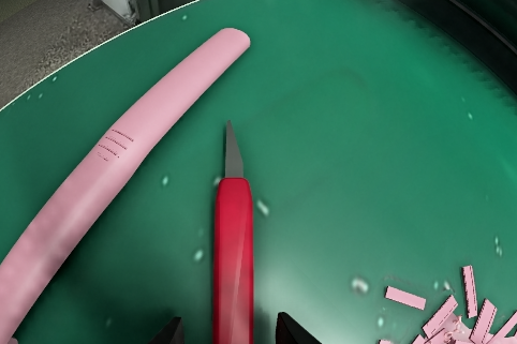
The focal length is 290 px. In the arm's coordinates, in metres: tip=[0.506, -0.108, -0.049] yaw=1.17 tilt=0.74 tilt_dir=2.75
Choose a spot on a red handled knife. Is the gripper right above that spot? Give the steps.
Red handled knife: at (233, 190)
Spot straight below the gripper: (229, 327)
Error right in the image ~ 0.002 m
Error up in the image ~ 0.062 m
Image right, in the arm's axes = (cos(yaw), sin(yaw)) = (cos(1.17), sin(1.17)) = (0.390, 0.921)
Image up, in the arm's axes = (-sin(yaw), cos(yaw)) = (-0.921, 0.390)
Move = error right * image right + error up * image up = 0.002 * (0.390, 0.921) + 0.062 * (-0.921, 0.390) = (-0.056, 0.026) m
Goal = tip + move = (0.506, -0.108) + (-0.056, 0.026) = (0.450, -0.082) m
Distance to move = sqrt((-0.056)**2 + 0.026**2) = 0.062 m
Lined up (within 0.02 m)? 0.062 >= 0.02, so no
